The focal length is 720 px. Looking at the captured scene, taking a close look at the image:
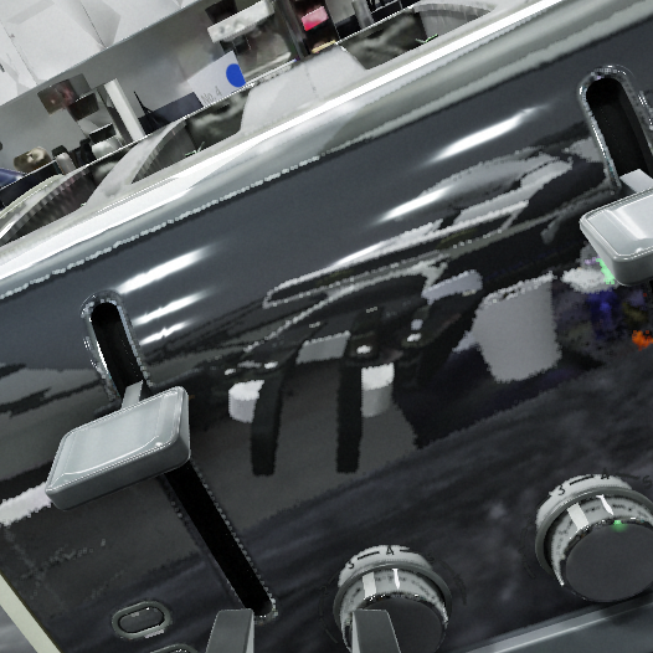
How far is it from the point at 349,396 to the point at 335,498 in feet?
0.093

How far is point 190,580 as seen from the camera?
0.188 meters

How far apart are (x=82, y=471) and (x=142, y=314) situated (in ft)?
0.134

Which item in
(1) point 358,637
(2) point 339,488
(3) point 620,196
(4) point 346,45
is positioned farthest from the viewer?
(4) point 346,45

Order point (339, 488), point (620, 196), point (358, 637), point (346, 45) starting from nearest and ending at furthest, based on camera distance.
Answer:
point (358, 637)
point (620, 196)
point (339, 488)
point (346, 45)

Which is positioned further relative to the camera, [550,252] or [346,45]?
[346,45]

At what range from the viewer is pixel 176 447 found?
0.143 meters

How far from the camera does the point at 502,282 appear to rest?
0.163 meters

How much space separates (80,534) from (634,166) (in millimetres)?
159

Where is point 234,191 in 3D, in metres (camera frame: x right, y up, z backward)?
(-0.022, 0.032, -0.175)

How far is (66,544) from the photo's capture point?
0.600 ft

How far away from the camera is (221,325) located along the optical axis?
6.59 inches

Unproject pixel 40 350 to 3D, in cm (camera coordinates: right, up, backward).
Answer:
(-7.0, -0.6, -17.4)

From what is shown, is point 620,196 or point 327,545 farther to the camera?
point 327,545

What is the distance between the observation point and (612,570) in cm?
17.8

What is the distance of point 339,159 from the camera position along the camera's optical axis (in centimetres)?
16.9

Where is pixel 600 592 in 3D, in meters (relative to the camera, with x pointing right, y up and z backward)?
(0.069, -0.067, -0.181)

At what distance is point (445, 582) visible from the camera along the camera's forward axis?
19.0cm

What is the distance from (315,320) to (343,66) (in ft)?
0.297

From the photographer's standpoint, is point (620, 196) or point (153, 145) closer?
point (620, 196)

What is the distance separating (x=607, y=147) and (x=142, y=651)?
0.174 m

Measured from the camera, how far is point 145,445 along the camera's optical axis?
0.145m
